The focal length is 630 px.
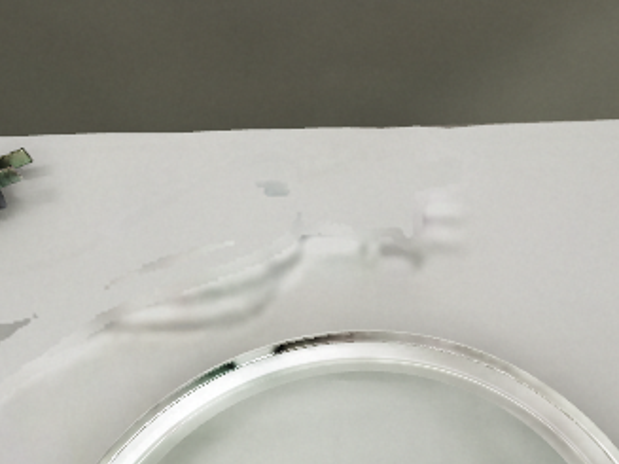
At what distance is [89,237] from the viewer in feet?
0.81

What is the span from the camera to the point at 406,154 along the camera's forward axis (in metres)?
0.24

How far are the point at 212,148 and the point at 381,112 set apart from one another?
0.81m

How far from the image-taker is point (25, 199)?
0.25 m

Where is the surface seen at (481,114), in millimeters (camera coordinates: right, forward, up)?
(281, 1035, 187)

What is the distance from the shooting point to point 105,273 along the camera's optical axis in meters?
0.24

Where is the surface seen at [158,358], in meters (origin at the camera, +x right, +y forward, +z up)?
(-0.054, 0.230, -0.046)

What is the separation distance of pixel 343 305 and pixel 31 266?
0.388ft

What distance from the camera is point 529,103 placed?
0.99m

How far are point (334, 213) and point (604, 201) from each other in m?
0.10

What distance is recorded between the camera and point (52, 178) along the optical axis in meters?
0.25

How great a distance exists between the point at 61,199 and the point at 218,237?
63 mm

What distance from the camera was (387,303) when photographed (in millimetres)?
227

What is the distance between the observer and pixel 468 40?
0.84 m

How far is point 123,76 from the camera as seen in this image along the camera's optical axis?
940mm

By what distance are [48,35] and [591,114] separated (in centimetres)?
80.7

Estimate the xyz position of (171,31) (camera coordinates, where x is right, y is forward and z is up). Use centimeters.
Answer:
(-16.9, 83.2, 24.6)
